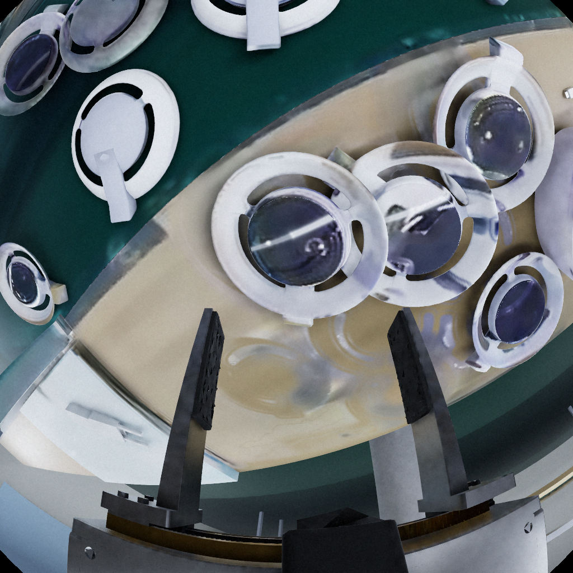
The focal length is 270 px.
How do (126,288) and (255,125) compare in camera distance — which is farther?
(126,288)

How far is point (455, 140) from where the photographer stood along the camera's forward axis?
15.9cm

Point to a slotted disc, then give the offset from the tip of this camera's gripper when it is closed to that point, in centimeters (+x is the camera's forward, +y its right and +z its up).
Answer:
(524, 293), offset (7.1, 23.6, 1.2)

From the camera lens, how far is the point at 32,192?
0.219 meters

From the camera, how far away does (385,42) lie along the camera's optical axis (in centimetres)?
14.8

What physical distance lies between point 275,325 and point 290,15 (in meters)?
0.283

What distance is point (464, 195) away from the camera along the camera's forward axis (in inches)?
7.11

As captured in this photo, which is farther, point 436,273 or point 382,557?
point 436,273

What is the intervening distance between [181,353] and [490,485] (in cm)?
30.6

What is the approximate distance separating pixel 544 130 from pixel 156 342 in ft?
1.502

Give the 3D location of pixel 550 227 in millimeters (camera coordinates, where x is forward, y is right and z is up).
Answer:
(164, 253, 57)

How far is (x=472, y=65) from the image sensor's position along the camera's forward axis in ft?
0.356

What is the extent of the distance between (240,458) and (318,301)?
0.350 m

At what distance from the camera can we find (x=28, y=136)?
0.185 m

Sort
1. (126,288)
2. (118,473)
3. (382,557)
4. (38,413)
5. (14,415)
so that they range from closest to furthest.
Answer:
(382,557)
(126,288)
(38,413)
(118,473)
(14,415)

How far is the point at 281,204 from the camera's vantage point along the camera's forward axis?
18.0cm

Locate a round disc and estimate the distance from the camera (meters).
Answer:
(18, 289), 0.250 meters

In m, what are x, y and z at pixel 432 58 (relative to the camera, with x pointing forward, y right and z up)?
(0.141, 0.121, 0.189)

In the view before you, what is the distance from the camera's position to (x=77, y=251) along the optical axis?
253 mm
